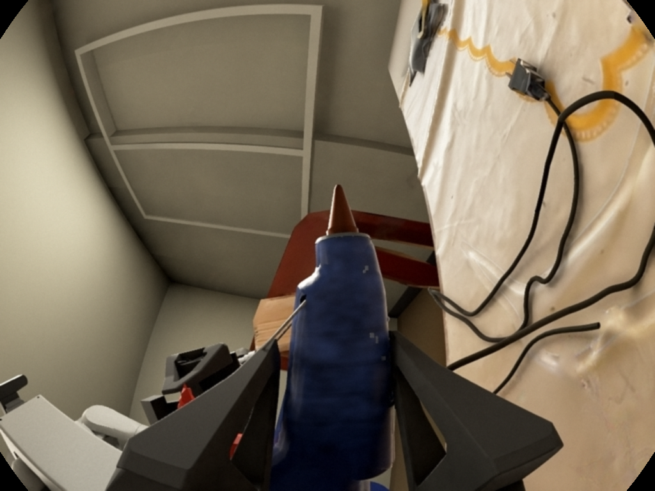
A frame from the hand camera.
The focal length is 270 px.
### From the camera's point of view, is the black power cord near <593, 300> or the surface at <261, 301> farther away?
That's the surface at <261, 301>.

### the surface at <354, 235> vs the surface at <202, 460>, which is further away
The surface at <354, 235> is further away.

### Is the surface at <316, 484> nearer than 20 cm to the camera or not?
Yep

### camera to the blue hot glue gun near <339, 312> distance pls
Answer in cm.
9.7 cm, roughly.

